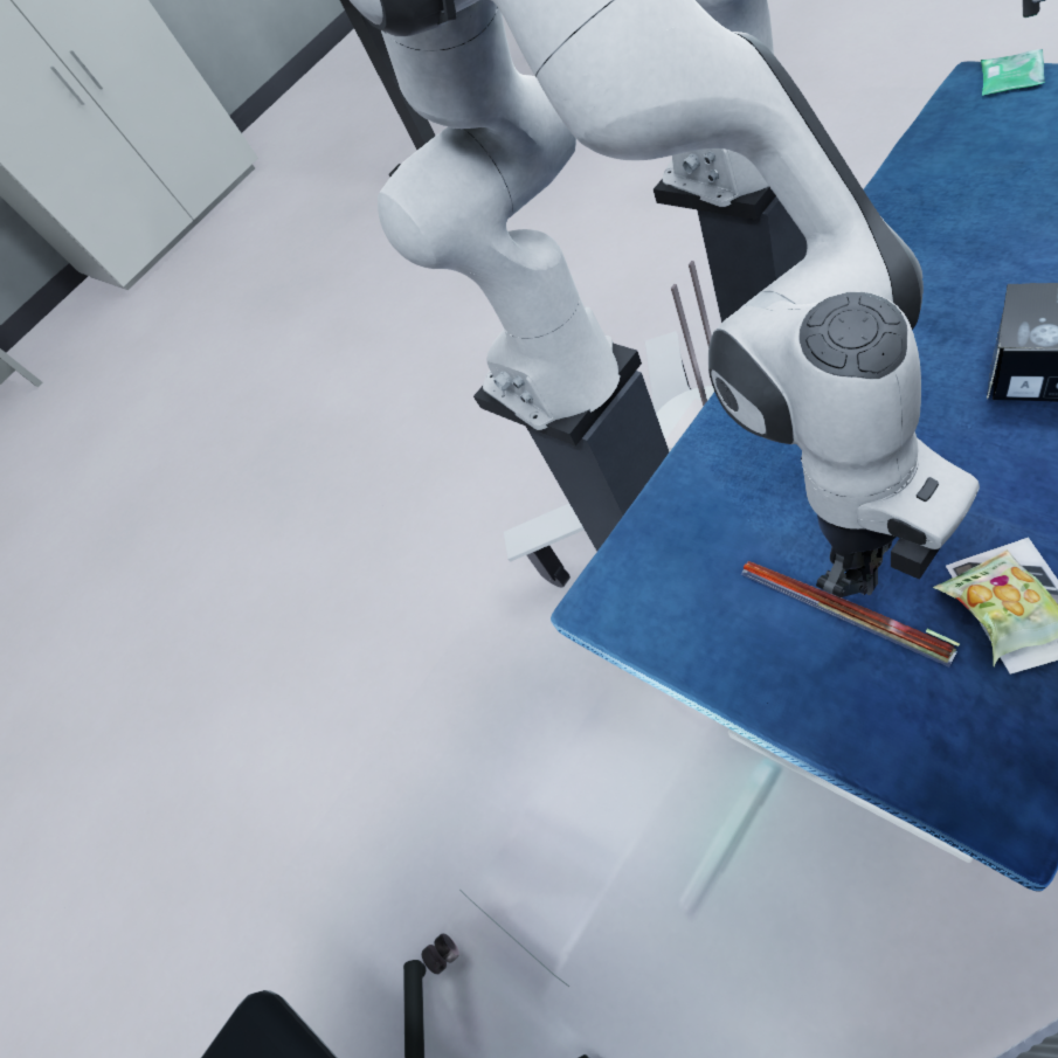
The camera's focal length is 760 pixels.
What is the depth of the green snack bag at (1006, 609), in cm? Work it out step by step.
True size ~ 10.4 cm
Endpoints: (973, 567), (1034, 645)
Size in the image = sqrt((1034 - 973)**2 + (645 - 567)**2) = 99 px
Distance = focal length * true size / size in the image = 760 * 10.4 / 99 = 79.8 cm
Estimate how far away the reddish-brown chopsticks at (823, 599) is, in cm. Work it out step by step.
True size ~ 24.6 cm
Endpoints: (744, 564), (953, 657)
Size in the image = sqrt((953 - 744)**2 + (657 - 564)**2) = 229 px
Distance = focal length * true size / size in the image = 760 * 24.6 / 229 = 81.6 cm
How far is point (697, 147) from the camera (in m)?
0.556
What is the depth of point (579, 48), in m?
0.479
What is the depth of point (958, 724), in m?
0.750
